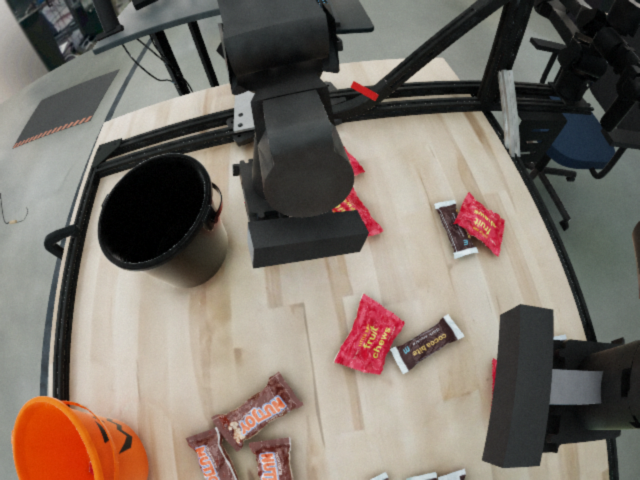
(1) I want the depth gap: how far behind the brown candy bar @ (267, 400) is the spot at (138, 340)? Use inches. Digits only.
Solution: 2.2
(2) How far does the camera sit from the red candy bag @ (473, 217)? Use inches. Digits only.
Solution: 15.0
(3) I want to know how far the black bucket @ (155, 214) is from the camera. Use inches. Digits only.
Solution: 15.6
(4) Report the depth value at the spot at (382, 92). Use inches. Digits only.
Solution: 17.7
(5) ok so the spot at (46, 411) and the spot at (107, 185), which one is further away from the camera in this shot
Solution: spot at (107, 185)
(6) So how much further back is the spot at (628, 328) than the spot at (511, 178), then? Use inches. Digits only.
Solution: 23.8
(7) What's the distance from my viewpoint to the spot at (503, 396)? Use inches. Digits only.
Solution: 5.6
